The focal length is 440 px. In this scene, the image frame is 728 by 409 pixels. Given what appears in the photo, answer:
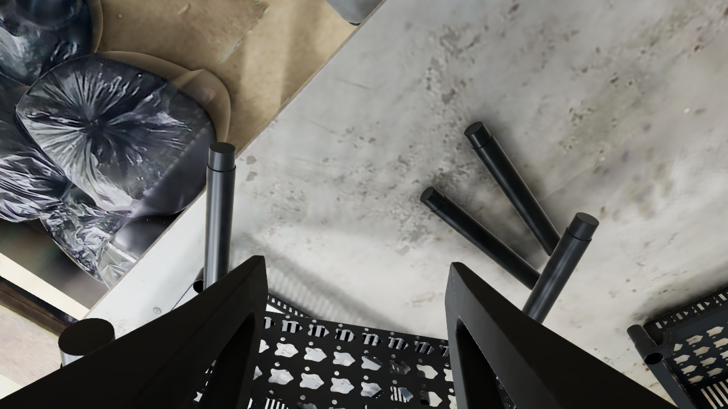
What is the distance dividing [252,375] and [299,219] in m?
0.268

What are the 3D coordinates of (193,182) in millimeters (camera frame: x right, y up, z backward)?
(-331, 44, -852)

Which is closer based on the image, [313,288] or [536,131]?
[536,131]

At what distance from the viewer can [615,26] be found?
11.39 inches

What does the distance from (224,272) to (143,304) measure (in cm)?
16.9

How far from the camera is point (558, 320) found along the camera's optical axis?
43.1cm

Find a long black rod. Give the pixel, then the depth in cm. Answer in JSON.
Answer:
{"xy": [438, 208], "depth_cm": 34.5}

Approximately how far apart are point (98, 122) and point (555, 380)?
96.0 cm

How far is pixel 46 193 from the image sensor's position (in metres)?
0.946

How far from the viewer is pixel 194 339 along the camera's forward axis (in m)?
0.071

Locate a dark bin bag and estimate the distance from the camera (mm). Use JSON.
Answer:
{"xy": [92, 108], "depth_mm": 832}

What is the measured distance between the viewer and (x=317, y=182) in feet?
1.159

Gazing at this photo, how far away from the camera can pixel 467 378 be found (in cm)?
10.0

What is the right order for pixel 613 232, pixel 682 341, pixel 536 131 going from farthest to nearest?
pixel 682 341
pixel 613 232
pixel 536 131

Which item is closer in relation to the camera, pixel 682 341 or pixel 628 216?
pixel 628 216

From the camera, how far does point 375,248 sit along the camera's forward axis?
387 millimetres

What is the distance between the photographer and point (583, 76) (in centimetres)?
30.7

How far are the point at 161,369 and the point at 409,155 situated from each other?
29.2 cm

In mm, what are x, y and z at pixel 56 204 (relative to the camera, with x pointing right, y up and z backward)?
(-691, 1, -987)
